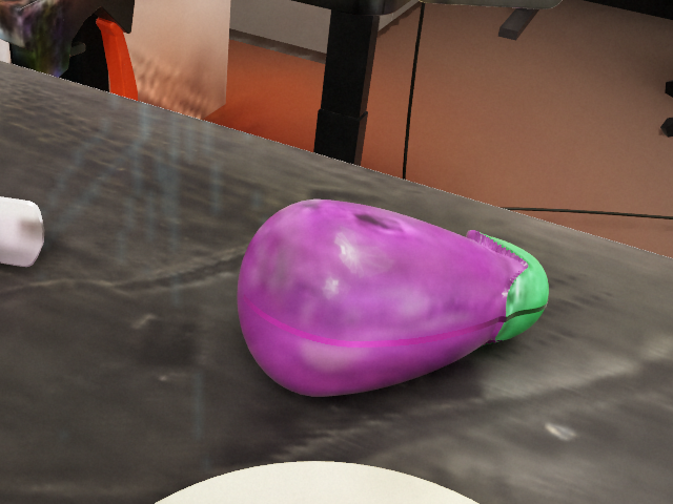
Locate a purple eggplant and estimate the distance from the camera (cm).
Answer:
[369, 328], 15.1 cm

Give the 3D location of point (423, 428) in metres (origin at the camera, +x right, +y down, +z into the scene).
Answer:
(0.018, 0.038, 0.170)

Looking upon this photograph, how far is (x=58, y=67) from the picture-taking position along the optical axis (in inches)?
19.14

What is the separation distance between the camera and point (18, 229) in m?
0.196

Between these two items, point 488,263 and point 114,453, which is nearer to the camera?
point 114,453

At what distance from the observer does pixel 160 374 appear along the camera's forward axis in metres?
0.174

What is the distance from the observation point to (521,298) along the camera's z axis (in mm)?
182

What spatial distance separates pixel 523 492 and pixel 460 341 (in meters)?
0.032

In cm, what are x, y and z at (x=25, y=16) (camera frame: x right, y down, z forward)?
(-17.5, -13.3, 45.0)

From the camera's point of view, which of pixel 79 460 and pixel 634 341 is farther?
pixel 634 341

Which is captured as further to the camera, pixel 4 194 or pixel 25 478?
pixel 4 194

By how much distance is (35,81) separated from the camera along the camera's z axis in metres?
0.295

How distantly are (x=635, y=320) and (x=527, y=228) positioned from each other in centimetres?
4.8

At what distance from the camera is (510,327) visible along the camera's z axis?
18.3 centimetres

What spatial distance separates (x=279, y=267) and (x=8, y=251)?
8.3 cm

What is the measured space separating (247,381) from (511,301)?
0.061 meters

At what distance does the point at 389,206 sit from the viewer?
9.81 inches

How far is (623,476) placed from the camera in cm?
16.6
